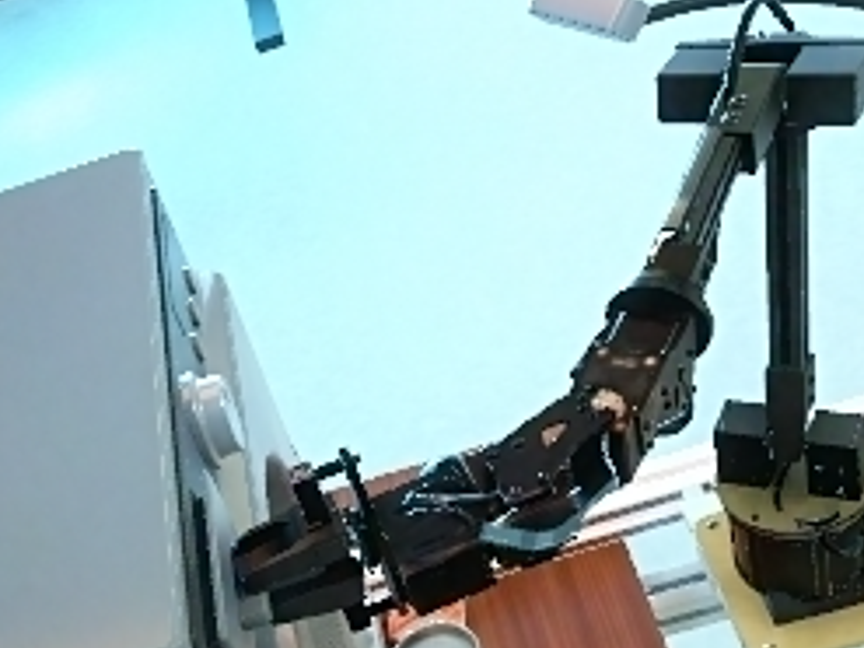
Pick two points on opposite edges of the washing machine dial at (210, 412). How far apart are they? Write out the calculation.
Physical size: about 4.1 cm
Edge pixels: (199, 378), (225, 458)
Size in pixels = sqrt((225 - 199)^2 + (458 - 378)^2) = 84 px
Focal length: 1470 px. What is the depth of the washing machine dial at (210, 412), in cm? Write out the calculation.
Distance from the camera = focal length * physical size / size in pixels = 1470 * 4.1 / 84 = 71.7 cm
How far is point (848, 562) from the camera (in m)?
0.96
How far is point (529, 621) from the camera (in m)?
1.13
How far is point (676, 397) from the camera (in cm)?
66.8
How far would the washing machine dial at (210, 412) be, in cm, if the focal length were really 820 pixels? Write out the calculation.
Distance from the camera = focal length * physical size / size in pixels = 820 * 4.1 / 84 = 40.0 cm
